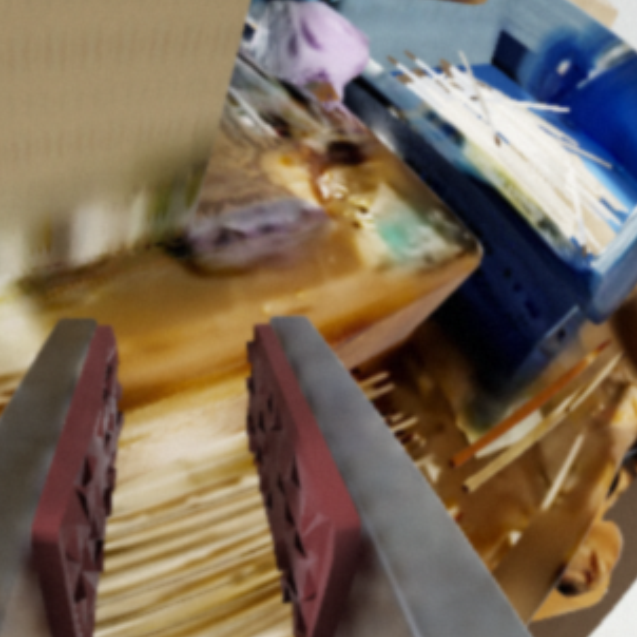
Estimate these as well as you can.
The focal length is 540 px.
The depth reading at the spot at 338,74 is 9.4in.
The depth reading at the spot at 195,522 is 7.6in.
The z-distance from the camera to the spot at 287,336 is 2.6in.
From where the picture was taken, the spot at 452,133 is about 12.1in away.
